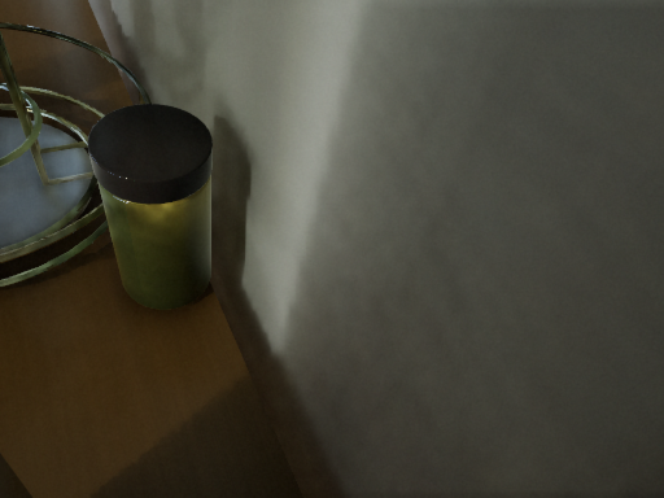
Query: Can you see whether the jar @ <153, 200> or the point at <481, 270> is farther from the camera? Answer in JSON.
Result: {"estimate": "jar @ <153, 200>"}
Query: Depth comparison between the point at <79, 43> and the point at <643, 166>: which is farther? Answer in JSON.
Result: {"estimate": "point at <79, 43>"}
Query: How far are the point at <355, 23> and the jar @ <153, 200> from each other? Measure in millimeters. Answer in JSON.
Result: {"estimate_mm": 102}
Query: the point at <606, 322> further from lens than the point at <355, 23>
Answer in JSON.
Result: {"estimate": false}
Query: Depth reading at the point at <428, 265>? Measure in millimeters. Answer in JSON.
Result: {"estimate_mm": 113}
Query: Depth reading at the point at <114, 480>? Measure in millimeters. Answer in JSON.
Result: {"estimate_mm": 192}
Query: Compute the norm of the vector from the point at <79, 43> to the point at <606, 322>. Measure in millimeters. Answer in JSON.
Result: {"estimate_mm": 311}
